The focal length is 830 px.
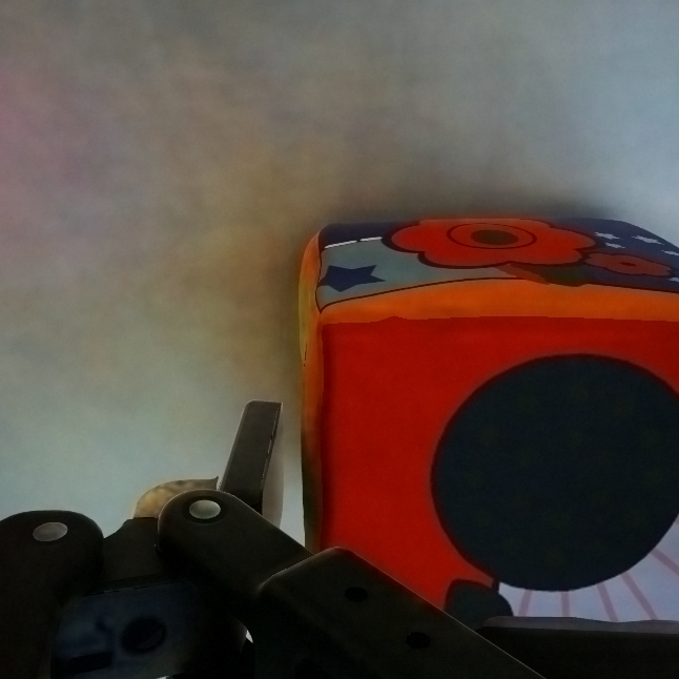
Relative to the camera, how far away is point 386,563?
13.3cm

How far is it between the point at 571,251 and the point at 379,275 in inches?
1.44

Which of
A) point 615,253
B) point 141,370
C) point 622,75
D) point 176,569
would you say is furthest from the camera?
point 141,370

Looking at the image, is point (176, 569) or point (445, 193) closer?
point (176, 569)

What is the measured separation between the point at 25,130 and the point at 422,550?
13.3 centimetres

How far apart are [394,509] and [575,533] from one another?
0.029 meters

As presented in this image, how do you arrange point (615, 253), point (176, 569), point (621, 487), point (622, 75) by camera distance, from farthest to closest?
point (622, 75) → point (615, 253) → point (621, 487) → point (176, 569)

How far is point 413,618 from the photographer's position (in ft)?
0.273

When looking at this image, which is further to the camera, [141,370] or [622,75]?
[141,370]

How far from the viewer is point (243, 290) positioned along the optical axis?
20.4cm

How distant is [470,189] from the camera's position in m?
0.195

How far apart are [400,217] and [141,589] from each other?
117 millimetres

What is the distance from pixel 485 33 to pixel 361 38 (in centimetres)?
2.8

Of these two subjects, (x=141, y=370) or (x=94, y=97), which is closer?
(x=94, y=97)

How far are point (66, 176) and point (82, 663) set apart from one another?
12.4cm

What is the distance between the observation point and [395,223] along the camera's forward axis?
0.171 metres

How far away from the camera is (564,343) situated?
12.1 cm

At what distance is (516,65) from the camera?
0.609 feet

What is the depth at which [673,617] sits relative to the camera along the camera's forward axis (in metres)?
0.136

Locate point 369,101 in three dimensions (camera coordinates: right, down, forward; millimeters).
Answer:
(7, -54, 189)

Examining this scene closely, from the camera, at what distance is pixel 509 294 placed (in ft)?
0.412

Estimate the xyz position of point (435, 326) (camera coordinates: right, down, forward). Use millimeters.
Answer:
(14, -2, 119)

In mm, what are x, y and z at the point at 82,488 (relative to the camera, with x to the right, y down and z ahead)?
(-68, 40, 222)
